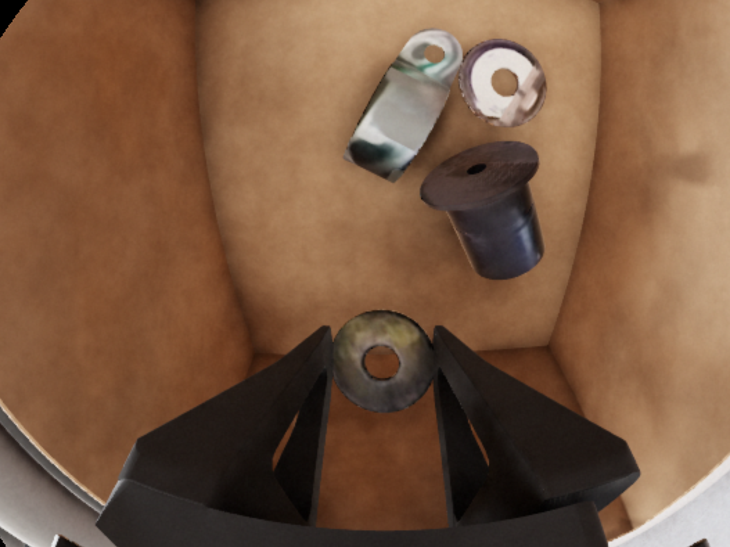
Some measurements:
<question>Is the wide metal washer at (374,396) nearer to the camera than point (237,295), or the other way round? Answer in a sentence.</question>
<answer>Of the wide metal washer at (374,396) and point (237,295), the one nearer the lens is the wide metal washer at (374,396).</answer>
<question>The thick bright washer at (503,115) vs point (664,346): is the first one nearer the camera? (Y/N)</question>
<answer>N</answer>
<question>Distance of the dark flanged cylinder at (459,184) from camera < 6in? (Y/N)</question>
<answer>Y</answer>
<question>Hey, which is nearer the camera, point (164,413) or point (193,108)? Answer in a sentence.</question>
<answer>Comparing point (164,413) with point (193,108), the nearer to the camera is point (164,413).</answer>
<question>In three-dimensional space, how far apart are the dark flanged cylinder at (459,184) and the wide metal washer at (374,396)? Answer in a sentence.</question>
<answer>The 3D distance between the dark flanged cylinder at (459,184) and the wide metal washer at (374,396) comes to 3.2in.</answer>
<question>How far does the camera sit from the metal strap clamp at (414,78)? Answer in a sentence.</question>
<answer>The z-distance from the camera to the metal strap clamp at (414,78) is 4.1in.</answer>
